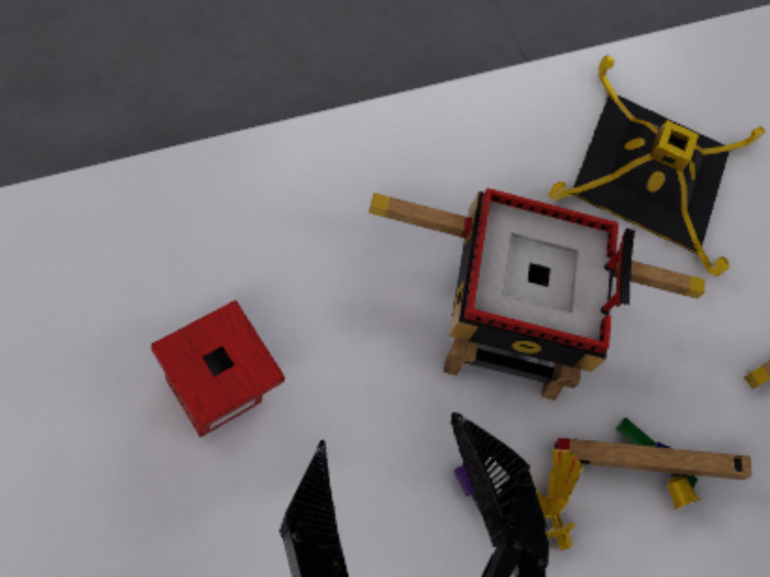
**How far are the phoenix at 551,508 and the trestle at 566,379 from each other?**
~9.8 centimeters.

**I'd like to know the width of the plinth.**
~13.3 centimeters.

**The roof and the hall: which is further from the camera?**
The roof.

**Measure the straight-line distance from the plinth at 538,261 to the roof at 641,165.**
~18.3 centimeters.

